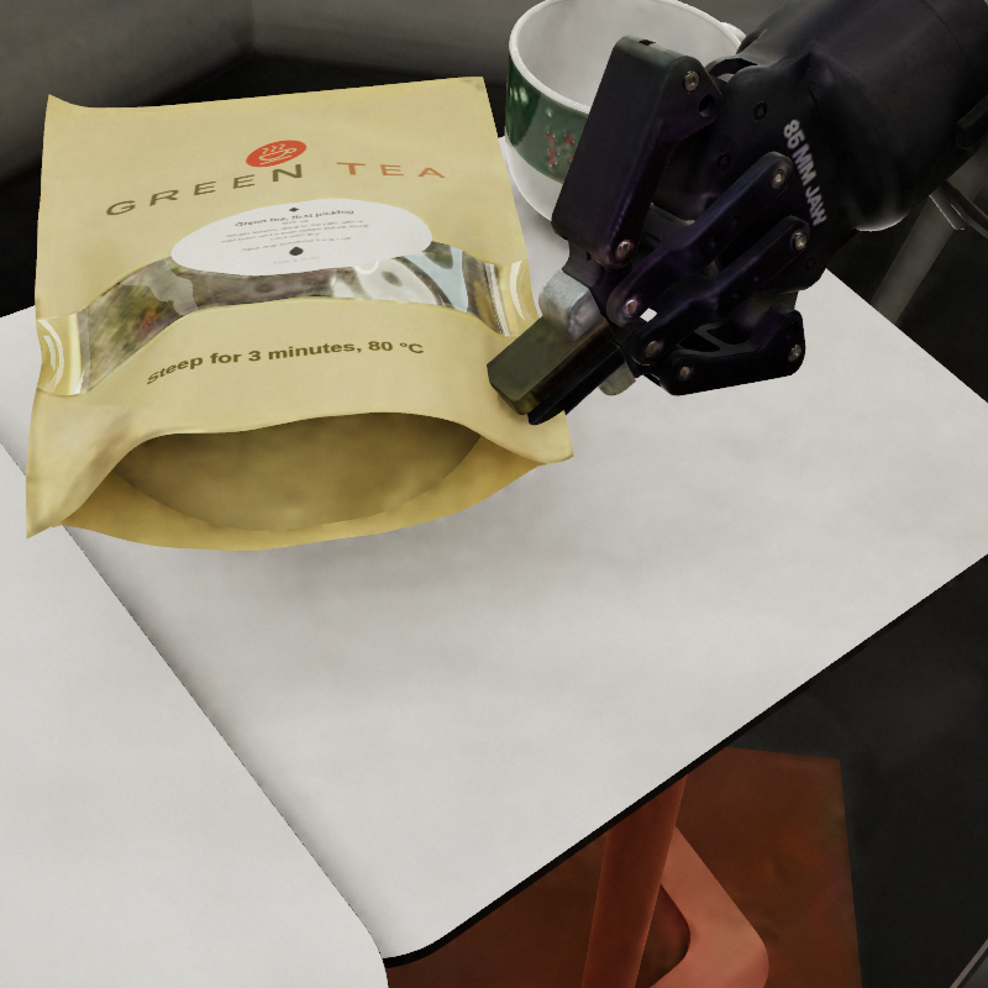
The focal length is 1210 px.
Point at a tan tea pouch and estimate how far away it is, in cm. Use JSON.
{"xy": [285, 337], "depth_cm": 34.7}
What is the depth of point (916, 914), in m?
1.071
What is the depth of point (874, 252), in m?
1.672
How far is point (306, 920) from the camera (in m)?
0.385
